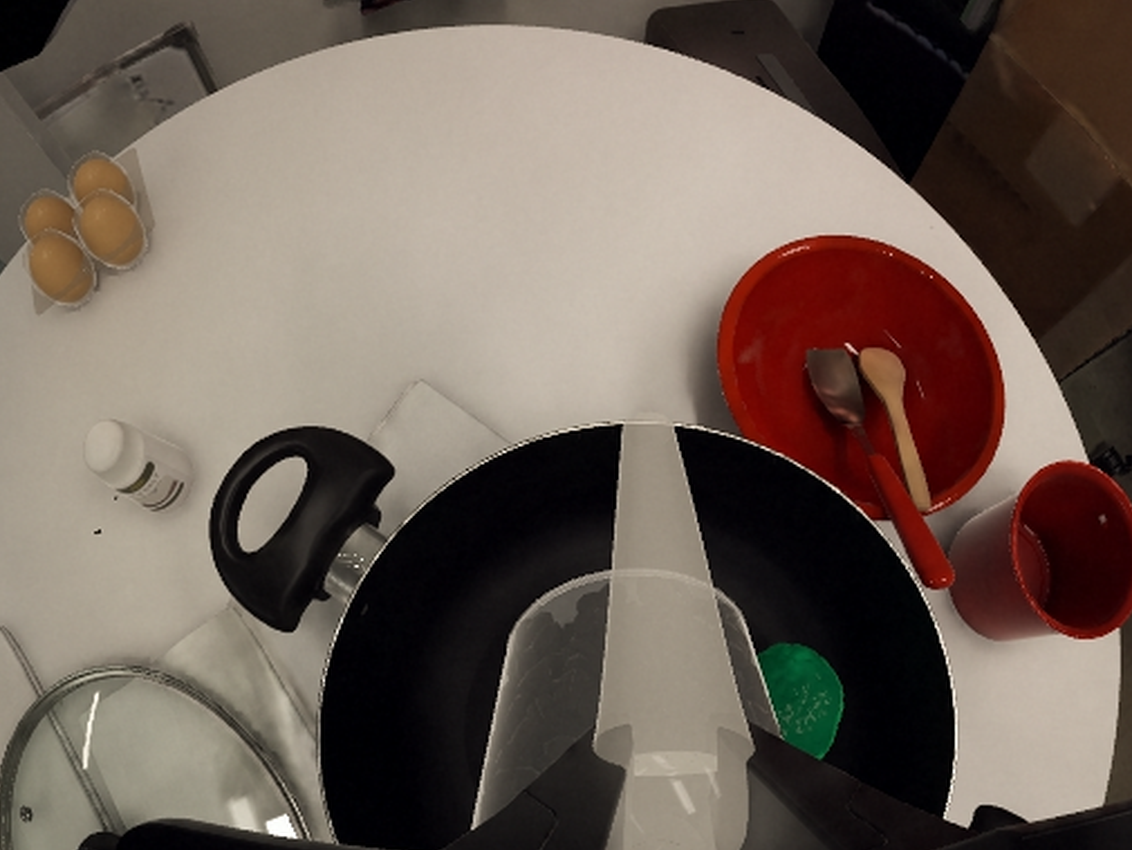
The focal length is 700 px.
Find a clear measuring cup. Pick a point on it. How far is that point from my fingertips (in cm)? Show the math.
Where the fingertips would meet: pixel (659, 745), depth: about 10.6 cm
Clear measuring cup: pixel (651, 709), depth: about 8.4 cm
Ahead = object depth - fingertip depth = 8.4 - 10.6 = -2.2 cm
Right of the fingertips: about -0.2 cm
Down from the fingertips: about -1.3 cm
Total distance = sqrt(ahead^2 + right^2 + down^2) = sqrt((-2.2)^2 + (-0.2)^2 + (-1.3)^2) = 2.6 cm
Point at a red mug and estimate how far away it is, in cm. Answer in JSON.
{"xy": [1023, 588], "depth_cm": 28.8}
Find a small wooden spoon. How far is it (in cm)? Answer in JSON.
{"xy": [891, 384], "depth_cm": 37.1}
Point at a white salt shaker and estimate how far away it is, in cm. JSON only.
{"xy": [110, 454], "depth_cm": 29.0}
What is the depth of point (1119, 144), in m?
0.42
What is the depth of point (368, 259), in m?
0.40
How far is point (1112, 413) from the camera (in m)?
1.20
